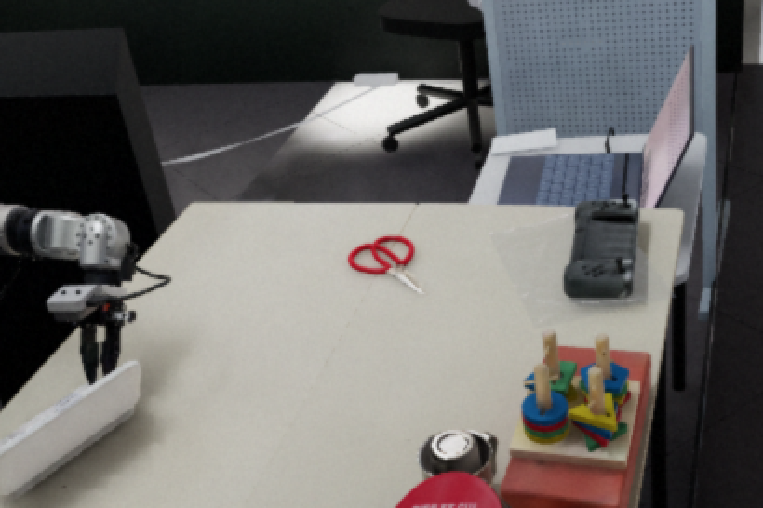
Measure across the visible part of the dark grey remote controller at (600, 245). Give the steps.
True size ≈ 8.1 cm
Edge pixels: (573, 243), (636, 248)
Size in the image = √((636 - 573)² + (248 - 243)²) = 63 px
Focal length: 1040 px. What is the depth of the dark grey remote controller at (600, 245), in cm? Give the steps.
Depth = focal length × true size / size in the image = 1040 × 8.1 / 63 = 133.7 cm
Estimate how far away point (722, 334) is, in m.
2.46
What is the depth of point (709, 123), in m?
2.34
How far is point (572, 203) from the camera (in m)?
1.86
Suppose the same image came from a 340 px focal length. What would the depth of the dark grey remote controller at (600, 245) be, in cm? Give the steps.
Depth = focal length × true size / size in the image = 340 × 8.1 / 63 = 43.7 cm
